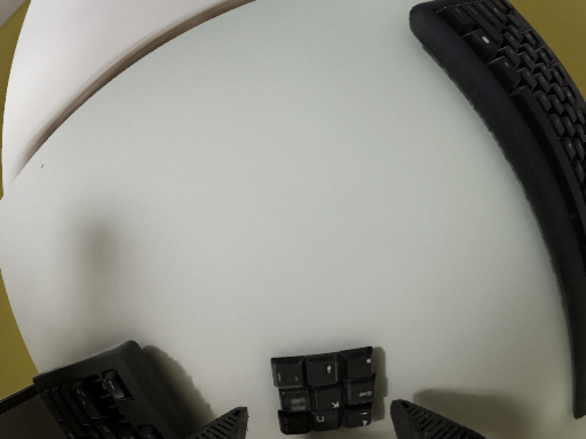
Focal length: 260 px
How far away does the black keycap @ 293,400 sit from the point where this was shot? In mm, please. Answer in a sentence. -> The z-distance from the camera to the black keycap @ 293,400 is 109 mm.
Compute the depth of the spot at pixel 100,434 in camera coordinates. In mm, please. Answer in a sentence. -> The estimated depth of the spot at pixel 100,434 from the camera is 92 mm.
The spot at pixel 242,417: less than 40 mm from camera? -> no
Looking at this photo, what's the depth of the spot at pixel 347,407? In mm, please. Answer in a sentence. -> The scene depth at the spot at pixel 347,407 is 110 mm.
Does the spot at pixel 473,12 sit beyond the 70 mm mark from the camera? -> yes
Looking at this photo, what's the depth of the spot at pixel 503,85? In mm, please. Answer in a sentence. -> The image puts the spot at pixel 503,85 at a depth of 108 mm.
Estimate depth: the spot at pixel 548,209. In mm, please. Answer in a sentence. -> The range from the camera to the spot at pixel 548,209 is 108 mm.
Between the spot at pixel 548,209 and the black keycap @ 293,400, what's the distance? In mm, please. Answer in a sentence. -> distance from the spot at pixel 548,209 to the black keycap @ 293,400 is roughly 191 mm
